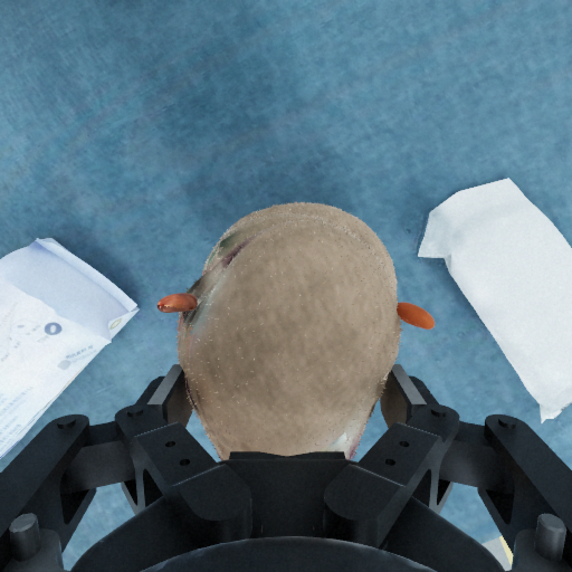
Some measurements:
Q: Which has more distance from the camera: the white pouch seen at x=497, y=237 or pixel x=22, y=520?
A: the white pouch seen at x=497, y=237
Q: How far does the camera sit from pixel x=35, y=485, in mm?
A: 95 millimetres
Q: What is the direct line distance between the white pouch seen at x=497, y=237 and pixel x=274, y=423, in mm?
A: 306 millimetres
